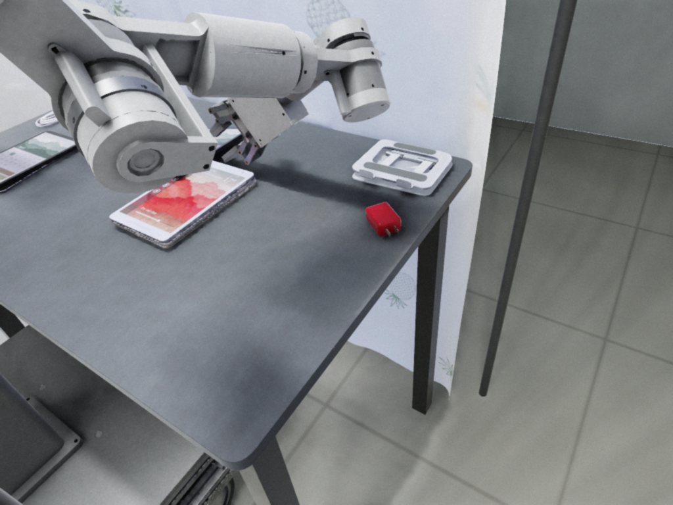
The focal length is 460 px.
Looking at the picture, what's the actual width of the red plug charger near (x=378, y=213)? 3.9 centimetres
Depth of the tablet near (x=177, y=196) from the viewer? 73.6 centimetres
